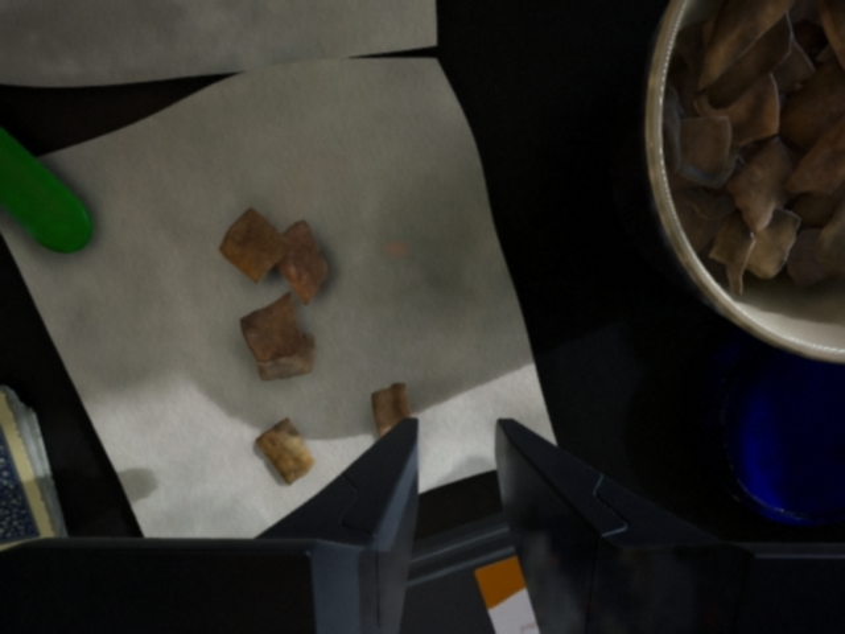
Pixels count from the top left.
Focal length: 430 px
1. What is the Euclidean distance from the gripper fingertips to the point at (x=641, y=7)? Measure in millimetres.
about 157 mm
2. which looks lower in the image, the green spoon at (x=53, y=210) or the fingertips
the fingertips
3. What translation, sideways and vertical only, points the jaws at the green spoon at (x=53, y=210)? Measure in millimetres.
132 mm to the left, 55 mm up
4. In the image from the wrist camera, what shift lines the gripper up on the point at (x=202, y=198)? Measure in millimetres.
85 mm to the left, 59 mm up
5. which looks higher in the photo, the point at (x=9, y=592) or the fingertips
the fingertips
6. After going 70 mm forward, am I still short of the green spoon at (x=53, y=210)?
no
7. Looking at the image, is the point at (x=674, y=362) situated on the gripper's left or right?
right
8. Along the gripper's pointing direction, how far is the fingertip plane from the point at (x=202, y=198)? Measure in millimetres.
about 57 mm
